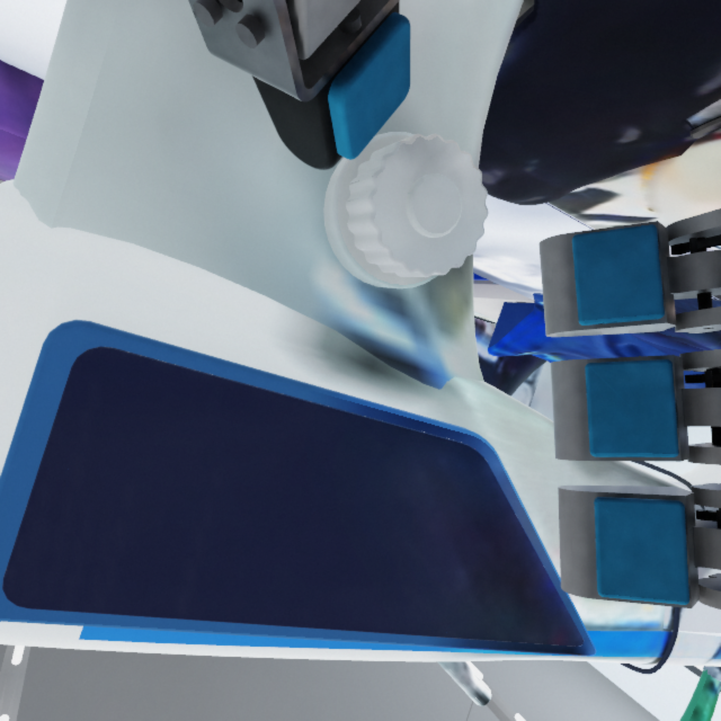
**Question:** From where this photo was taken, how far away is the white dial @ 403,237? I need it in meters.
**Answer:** 0.125 meters

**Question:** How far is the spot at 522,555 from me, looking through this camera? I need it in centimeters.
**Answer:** 17.8 centimeters

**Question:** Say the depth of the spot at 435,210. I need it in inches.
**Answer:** 4.9 inches

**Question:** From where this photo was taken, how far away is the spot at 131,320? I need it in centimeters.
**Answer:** 12.2 centimeters

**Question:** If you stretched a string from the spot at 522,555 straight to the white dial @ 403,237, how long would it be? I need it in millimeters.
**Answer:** 113 millimeters

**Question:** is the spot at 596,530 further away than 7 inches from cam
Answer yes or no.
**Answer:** No

